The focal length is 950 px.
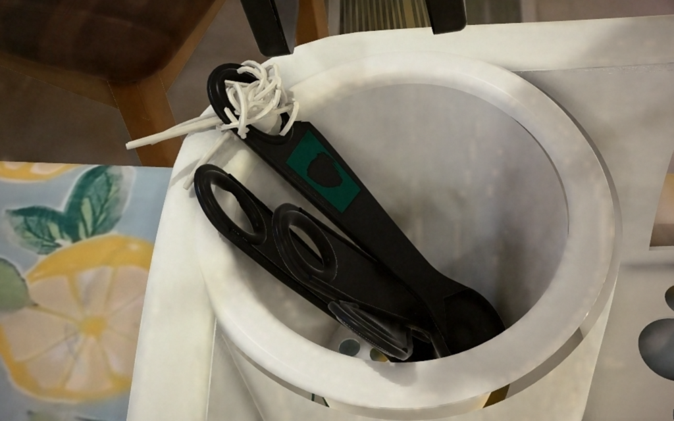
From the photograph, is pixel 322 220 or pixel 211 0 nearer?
pixel 322 220

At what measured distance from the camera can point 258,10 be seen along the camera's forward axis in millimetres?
193

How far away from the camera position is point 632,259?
13.95 inches

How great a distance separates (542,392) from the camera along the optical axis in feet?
0.817

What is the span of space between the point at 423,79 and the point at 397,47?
0.044 feet

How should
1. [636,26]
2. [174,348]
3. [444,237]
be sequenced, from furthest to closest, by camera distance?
[444,237], [636,26], [174,348]

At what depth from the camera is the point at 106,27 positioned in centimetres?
91.1

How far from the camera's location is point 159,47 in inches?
35.86

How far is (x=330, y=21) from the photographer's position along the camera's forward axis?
1523 mm

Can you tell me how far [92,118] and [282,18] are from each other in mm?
1316

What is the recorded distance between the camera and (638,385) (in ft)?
1.082

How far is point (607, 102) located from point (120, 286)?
0.204 m

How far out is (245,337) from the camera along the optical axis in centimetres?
24.6

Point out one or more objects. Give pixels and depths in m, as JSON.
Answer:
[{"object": "large black spoon", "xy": [388, 339], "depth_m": 0.229}, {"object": "medium black measuring spoon", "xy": [352, 268], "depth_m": 0.277}]

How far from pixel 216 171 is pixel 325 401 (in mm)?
119

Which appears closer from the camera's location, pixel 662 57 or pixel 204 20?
pixel 662 57

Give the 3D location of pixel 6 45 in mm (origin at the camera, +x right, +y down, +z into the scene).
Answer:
(-331, -165, 949)

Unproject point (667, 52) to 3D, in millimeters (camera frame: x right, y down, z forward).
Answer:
(100, -47, 285)
